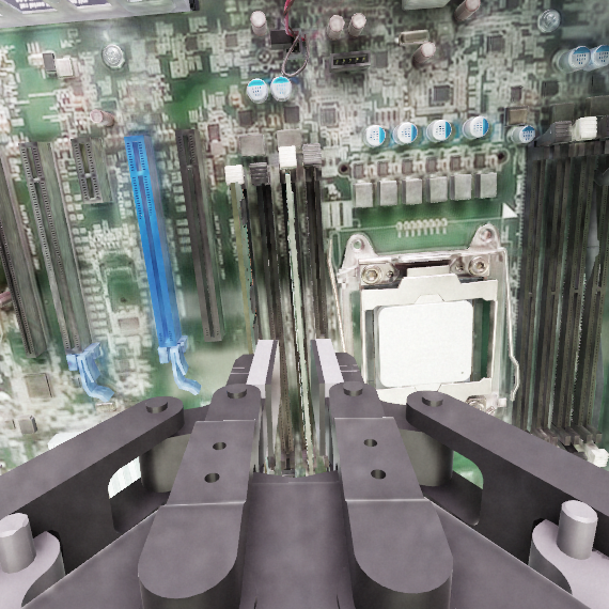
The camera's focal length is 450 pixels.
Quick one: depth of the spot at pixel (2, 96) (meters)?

0.178 meters

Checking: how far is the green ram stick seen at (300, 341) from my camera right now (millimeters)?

177 millimeters

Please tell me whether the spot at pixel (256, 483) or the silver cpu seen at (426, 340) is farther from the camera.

the silver cpu seen at (426, 340)

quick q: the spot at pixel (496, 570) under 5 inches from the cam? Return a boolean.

true

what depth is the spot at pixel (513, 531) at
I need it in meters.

0.088 meters

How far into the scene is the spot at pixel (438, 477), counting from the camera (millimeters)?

108 millimeters

